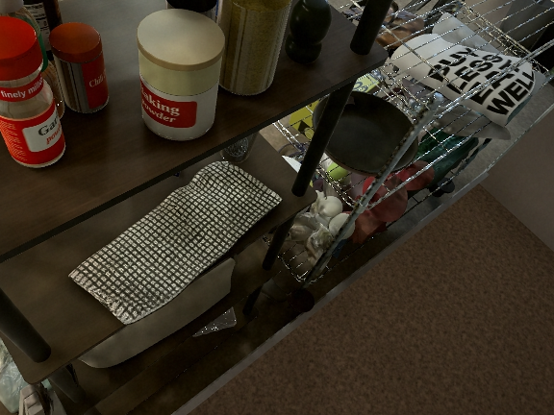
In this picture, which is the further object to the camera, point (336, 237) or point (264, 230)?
point (336, 237)

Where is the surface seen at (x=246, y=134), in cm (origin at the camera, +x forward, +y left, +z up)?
(50.7, 3.5, 8.2)

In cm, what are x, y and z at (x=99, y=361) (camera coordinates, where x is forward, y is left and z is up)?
(93.9, 37.7, -32.8)

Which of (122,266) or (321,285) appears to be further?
(321,285)

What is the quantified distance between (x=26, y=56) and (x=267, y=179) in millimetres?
609

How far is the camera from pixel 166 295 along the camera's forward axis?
2.363 feet

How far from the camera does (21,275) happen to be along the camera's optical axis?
703mm

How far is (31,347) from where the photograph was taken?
58.1 cm

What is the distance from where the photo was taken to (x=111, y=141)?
45.5 cm

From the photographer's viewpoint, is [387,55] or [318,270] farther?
[318,270]

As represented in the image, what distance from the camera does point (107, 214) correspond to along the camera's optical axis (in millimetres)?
792

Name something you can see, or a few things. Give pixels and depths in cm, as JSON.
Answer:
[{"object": "spice jar", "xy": [31, 134], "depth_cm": 37.9}, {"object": "dark pepper mill", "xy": [300, 48], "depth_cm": 55.5}]

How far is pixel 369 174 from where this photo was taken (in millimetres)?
982

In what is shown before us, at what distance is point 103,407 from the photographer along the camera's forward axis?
1242 mm

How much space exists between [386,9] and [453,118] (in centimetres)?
74.2

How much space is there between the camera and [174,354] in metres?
1.360

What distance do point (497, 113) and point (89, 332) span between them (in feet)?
3.629

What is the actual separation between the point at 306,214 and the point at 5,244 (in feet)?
3.277
